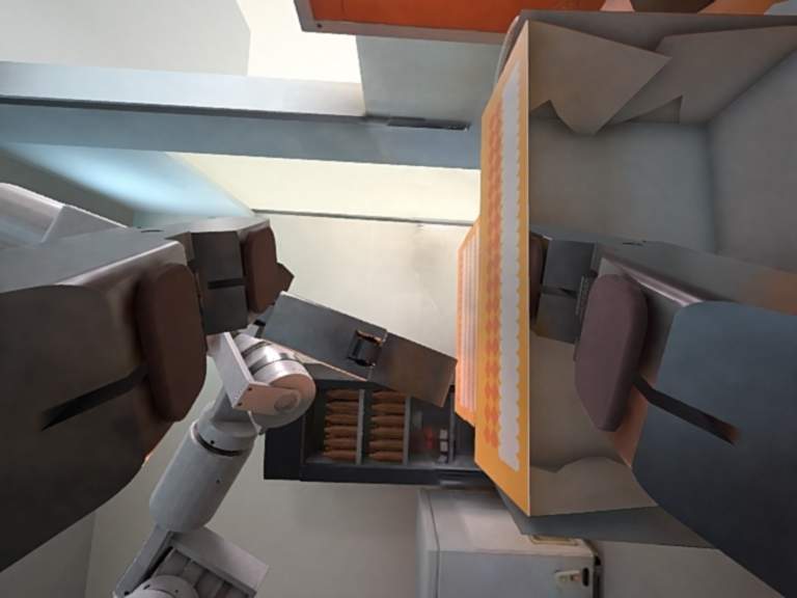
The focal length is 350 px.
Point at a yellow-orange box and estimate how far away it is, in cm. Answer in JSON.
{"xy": [463, 254], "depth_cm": 35.5}
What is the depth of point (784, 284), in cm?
5.6
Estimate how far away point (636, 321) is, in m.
0.059
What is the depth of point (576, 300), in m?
0.110
